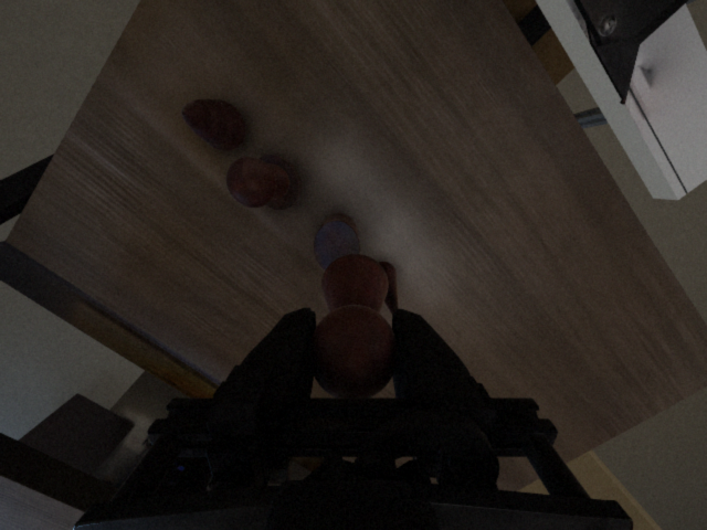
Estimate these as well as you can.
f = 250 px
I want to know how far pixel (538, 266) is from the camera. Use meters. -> 0.238 m
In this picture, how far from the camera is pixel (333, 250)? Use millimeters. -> 189 mm
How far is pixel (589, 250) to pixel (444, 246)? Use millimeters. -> 134 mm
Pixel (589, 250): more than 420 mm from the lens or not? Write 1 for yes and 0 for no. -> 0
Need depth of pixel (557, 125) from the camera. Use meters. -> 0.198 m
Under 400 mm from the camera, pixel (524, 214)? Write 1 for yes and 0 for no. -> 1
